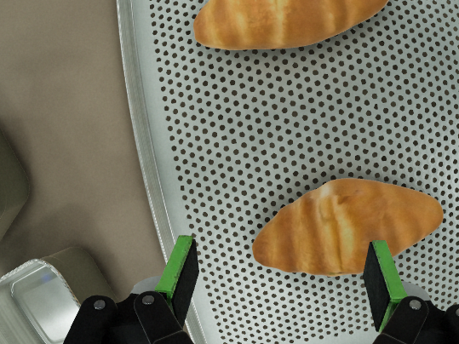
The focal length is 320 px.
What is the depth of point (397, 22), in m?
0.22
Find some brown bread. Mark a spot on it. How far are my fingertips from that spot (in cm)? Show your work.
Where the fingertips would meet: pixel (281, 243), depth ≈ 15.9 cm
Brown bread: pixel (338, 206), depth ≈ 20.6 cm
Ahead = object depth − fingertip depth = 20.6 − 15.9 = 4.7 cm
Right of the fingertips ≈ 3.9 cm
Down from the fingertips ≈ -1.4 cm
Total distance = √(ahead² + right² + down²) = √(4.7² + 3.9² + (-1.4)²) = 6.3 cm
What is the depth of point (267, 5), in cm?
18.3
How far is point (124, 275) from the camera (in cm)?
27.3
